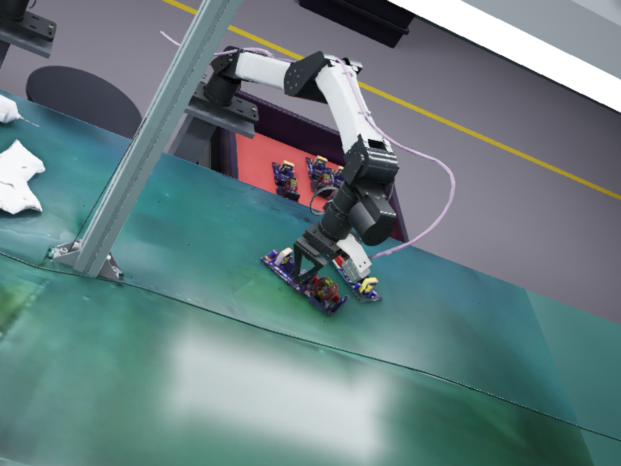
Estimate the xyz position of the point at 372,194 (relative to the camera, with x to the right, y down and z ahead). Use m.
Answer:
(0.106, -0.066, 1.776)

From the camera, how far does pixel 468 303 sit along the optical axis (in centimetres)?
219.3

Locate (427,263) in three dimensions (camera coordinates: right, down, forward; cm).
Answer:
(25.2, 6.6, 223.6)

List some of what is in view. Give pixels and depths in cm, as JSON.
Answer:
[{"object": "circuit board", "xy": [330, 298], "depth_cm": 190.8}, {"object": "white adhesive dispenser", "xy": [5, 116], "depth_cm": 183.0}, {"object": "white crumpled cloth", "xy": [14, 196], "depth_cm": 168.7}, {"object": "metal post", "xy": [114, 203], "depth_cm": 158.0}]

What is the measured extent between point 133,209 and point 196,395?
1.391 ft

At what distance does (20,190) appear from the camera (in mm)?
1716

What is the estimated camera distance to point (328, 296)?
6.246ft

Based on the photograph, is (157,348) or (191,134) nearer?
(157,348)

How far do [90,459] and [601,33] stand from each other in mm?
1059

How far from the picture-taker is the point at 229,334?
1728 millimetres

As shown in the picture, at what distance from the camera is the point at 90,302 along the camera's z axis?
161.8cm

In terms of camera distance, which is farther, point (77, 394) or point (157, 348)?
point (157, 348)

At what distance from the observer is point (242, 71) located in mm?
2103

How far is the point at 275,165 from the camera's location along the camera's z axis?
269.7 cm

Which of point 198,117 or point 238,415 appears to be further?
point 198,117

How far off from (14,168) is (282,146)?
3.761ft

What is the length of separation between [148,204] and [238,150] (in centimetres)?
80.5

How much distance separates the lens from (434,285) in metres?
2.18
